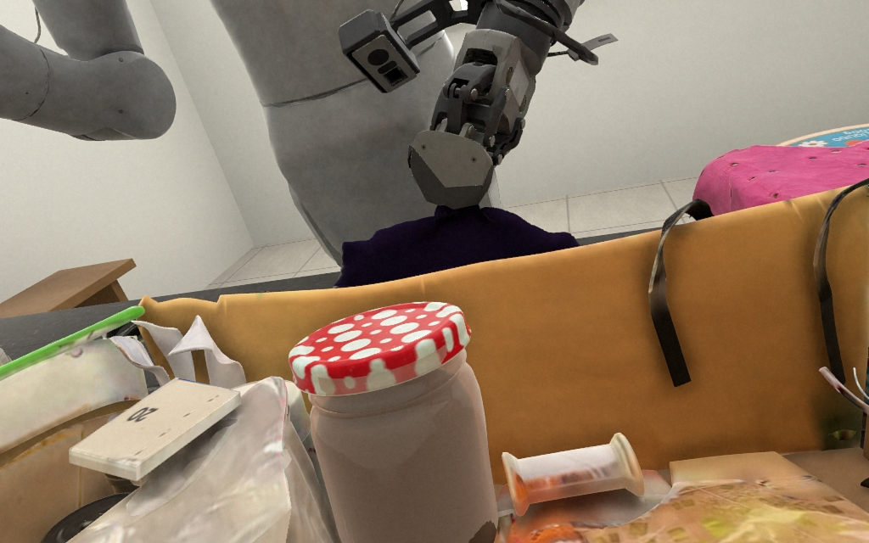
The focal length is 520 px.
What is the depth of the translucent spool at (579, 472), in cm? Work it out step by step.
Actual size ~ 4.5 cm
Edge pixels: (508, 485), (638, 463)
Size in the image = sqrt((638 - 508)**2 + (485 - 463)**2) = 132 px
Depth = focal length * actual size / size in the image = 520 * 4.5 / 132 = 17.7 cm
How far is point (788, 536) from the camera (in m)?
0.153
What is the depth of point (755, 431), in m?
0.215
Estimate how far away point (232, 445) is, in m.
0.152
